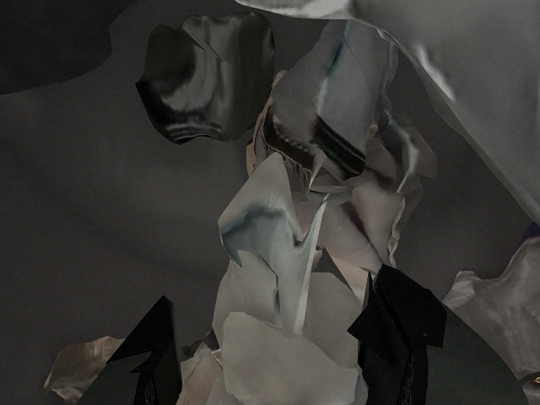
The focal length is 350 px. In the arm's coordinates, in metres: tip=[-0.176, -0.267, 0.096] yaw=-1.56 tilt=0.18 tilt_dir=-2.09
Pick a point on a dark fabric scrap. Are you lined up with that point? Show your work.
Dark fabric scrap: pixel (234, 71)
Where the gripper would land: (238, 177)
Gap right in the image ≈ -0.001 m
Gap up in the image ≈ 0.063 m
Image right, in the arm's axes = (cos(yaw), sin(yaw)) = (cos(-1.56), sin(-1.56)) = (0.011, -1.000)
Image up, in the arm's axes = (-sin(yaw), cos(yaw)) = (1.000, 0.011)
Move = gap right × image right + gap up × image up = -0.001 × (0.011, -1.000) + 0.063 × (1.000, 0.011) = (0.063, 0.002) m
New position = tip + move = (-0.176, -0.267) + (0.063, 0.002) = (-0.113, -0.265) m
Distance to move = √(0.063² + 0.002²) = 0.063 m
Lined up (within 0.02 m)? 0.063 ≥ 0.02, so no
